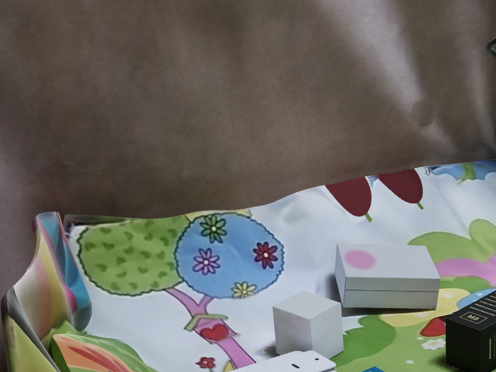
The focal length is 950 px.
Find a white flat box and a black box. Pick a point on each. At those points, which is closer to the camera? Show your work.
White flat box: pixel (361, 284), depth ≈ 78.3 cm
Black box: pixel (482, 324), depth ≈ 68.4 cm
Compare the depths: 68.4 < 78.3
Closer to the camera: black box
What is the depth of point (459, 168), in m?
0.970
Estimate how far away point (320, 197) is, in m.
0.897
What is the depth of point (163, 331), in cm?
76.9
